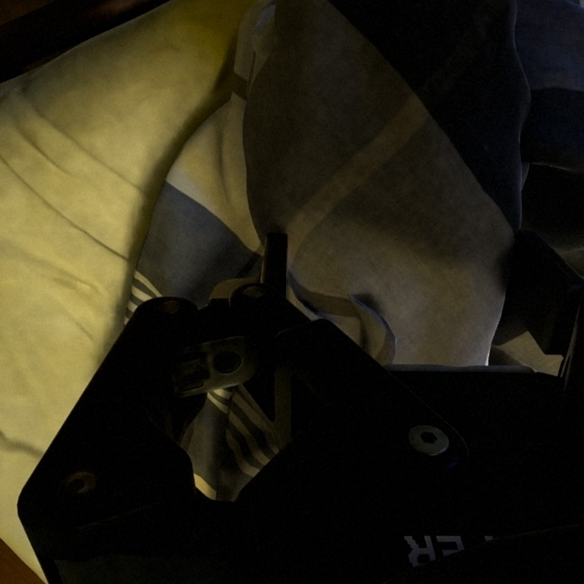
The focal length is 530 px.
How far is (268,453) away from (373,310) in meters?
0.123

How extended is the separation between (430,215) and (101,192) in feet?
0.791

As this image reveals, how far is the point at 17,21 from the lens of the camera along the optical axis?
1.383 feet

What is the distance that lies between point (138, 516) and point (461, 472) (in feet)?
0.148

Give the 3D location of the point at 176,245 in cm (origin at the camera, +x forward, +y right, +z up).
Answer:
(29.8, -6.6, 2.6)

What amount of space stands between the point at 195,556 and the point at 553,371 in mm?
187

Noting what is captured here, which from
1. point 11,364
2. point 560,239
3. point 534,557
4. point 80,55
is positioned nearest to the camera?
point 534,557

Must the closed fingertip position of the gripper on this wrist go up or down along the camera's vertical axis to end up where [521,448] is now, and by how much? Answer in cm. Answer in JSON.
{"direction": "down", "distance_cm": 3.9}

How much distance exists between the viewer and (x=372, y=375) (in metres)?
0.089

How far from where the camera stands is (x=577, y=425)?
0.078 metres

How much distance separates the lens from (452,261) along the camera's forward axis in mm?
153

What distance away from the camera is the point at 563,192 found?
0.592ft

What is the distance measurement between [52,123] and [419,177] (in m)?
0.259

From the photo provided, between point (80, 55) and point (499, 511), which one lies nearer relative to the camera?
point (499, 511)

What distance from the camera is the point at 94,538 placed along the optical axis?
0.235ft

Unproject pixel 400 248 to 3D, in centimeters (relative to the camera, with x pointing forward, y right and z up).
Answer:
(15.1, 3.1, 1.3)

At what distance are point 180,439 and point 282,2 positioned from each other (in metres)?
0.119

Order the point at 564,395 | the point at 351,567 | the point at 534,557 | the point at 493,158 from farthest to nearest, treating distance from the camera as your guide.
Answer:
the point at 493,158 > the point at 564,395 > the point at 351,567 > the point at 534,557

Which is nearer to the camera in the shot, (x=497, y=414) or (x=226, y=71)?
(x=497, y=414)

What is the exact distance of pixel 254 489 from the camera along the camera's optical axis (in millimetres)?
77

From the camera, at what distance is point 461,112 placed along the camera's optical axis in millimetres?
140

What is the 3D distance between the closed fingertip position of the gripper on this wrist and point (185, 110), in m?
0.182

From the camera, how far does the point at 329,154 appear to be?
0.144m

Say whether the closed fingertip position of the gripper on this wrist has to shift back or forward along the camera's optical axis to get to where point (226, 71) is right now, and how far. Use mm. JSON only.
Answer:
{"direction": "forward", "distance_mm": 119}

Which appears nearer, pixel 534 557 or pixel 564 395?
pixel 534 557

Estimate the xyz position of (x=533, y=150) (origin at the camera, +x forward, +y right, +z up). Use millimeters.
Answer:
(162, 74, 43)

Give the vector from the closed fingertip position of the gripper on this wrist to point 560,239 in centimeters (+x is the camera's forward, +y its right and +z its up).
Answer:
(1.1, 6.0, 0.4)
